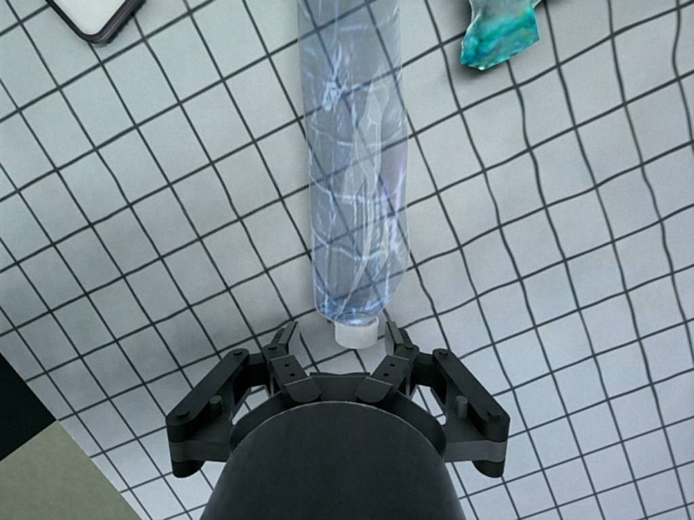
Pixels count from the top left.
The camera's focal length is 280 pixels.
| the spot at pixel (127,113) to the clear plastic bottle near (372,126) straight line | 7.5 in |
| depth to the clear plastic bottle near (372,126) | 7.0 in |
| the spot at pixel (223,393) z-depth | 5.2 in |
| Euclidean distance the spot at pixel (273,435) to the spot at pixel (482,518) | 13.3 in |
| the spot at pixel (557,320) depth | 9.6 in |
